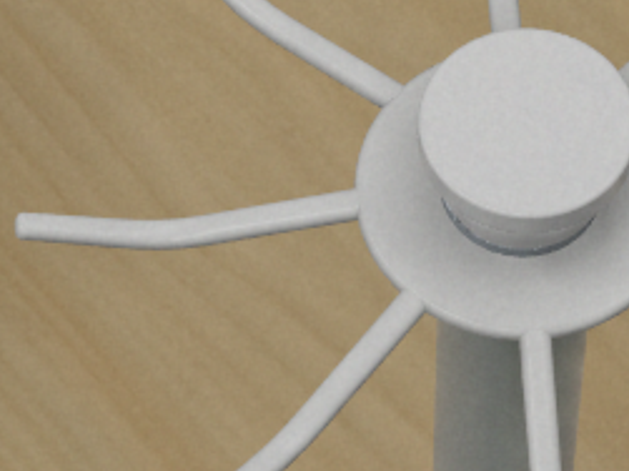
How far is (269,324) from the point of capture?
98.4 cm

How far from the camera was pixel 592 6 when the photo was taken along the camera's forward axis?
102.3cm

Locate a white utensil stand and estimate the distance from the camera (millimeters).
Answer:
(482,447), 543 millimeters

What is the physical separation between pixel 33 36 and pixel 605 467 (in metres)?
0.176

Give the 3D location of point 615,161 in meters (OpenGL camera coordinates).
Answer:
(0.034, 0.008, -0.483)

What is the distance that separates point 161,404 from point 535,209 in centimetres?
50.0

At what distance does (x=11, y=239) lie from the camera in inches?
39.18

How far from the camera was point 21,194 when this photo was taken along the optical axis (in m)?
1.001

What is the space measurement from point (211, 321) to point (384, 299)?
4.1 cm

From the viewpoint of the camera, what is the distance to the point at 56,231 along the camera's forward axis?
0.497 meters

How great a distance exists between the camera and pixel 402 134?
0.502 metres

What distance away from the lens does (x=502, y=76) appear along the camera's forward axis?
1.603ft

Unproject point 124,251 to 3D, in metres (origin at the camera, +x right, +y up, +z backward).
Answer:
(-0.045, -0.004, -0.993)

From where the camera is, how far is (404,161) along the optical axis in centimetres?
50.0

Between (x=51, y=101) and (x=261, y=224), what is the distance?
0.517m
